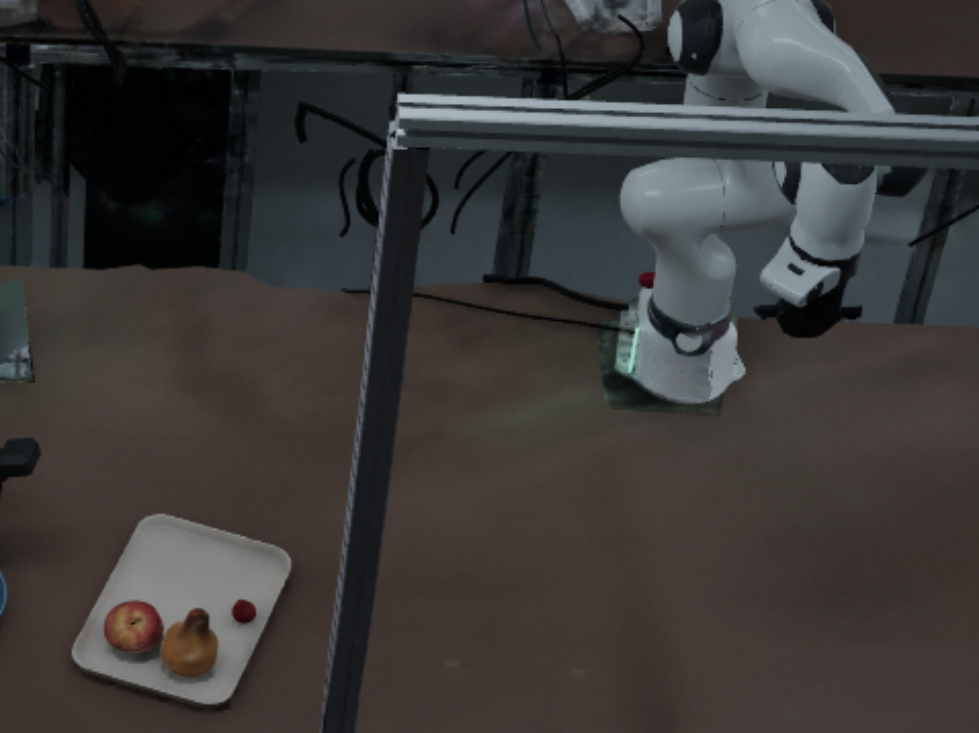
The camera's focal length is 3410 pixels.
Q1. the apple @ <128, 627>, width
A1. 0.08 metres, roughly.

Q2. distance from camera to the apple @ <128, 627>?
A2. I'd say 4.44 metres.

